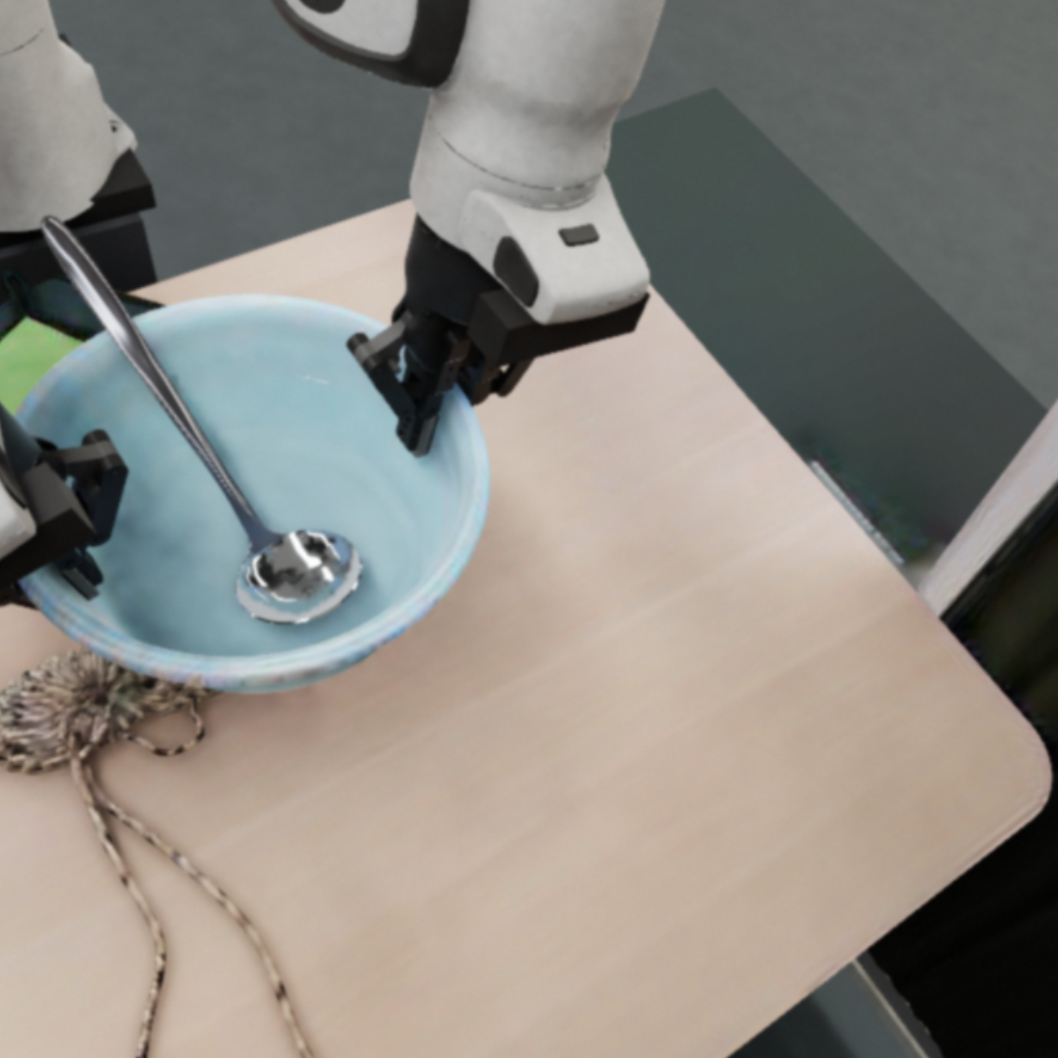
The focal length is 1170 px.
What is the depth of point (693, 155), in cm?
217.6
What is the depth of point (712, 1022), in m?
0.69
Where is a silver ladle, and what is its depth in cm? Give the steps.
Pixel: (170, 397)
Edge pixels: (45, 215), (200, 448)
Apparent size = sqrt((200 - 45)**2 + (448 - 215)**2) = 280 px
Actual size ~ 15.2 cm
Depth = focal length * actual size / apparent size = 1170 * 15.2 / 280 = 63.5 cm
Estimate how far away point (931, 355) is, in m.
2.00
